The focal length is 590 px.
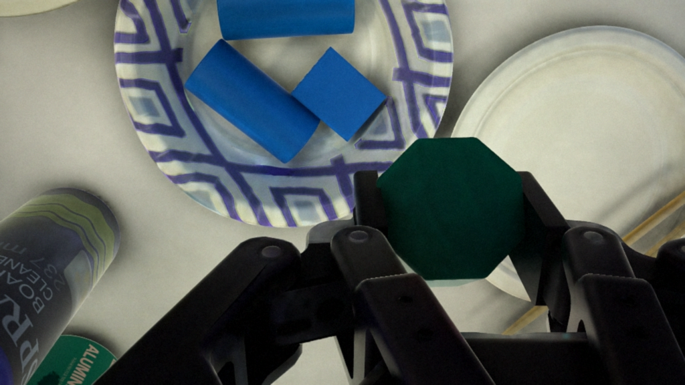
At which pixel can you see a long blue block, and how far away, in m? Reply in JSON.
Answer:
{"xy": [248, 92], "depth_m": 0.268}

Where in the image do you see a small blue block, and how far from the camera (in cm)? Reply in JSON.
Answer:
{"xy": [348, 93], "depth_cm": 28.1}

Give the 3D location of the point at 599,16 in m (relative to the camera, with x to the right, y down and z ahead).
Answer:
(0.132, -0.091, 0.304)

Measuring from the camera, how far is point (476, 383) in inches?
3.17

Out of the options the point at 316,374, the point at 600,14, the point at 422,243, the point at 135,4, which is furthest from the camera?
the point at 316,374

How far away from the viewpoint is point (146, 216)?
1.024 ft

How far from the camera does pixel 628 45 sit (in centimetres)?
29.2

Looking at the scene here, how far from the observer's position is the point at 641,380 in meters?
0.082

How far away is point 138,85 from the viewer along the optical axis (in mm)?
256

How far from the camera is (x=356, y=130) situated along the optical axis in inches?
11.28

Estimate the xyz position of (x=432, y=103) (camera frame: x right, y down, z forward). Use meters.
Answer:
(0.041, -0.041, 0.269)

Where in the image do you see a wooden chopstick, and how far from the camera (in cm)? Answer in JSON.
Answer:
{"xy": [664, 210], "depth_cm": 31.6}

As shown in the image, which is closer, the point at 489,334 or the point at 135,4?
the point at 489,334

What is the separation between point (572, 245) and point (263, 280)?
0.212 feet

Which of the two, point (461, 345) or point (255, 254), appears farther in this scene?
point (255, 254)

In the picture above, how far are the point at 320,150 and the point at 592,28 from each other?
14.7 centimetres

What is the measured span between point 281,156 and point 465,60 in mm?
108

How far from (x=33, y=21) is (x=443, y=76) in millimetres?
195

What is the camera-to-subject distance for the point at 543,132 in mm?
316

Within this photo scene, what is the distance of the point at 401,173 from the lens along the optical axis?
15.6 cm
